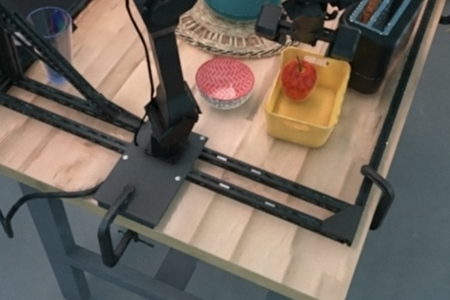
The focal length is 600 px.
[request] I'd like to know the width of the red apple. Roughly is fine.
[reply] 7 cm
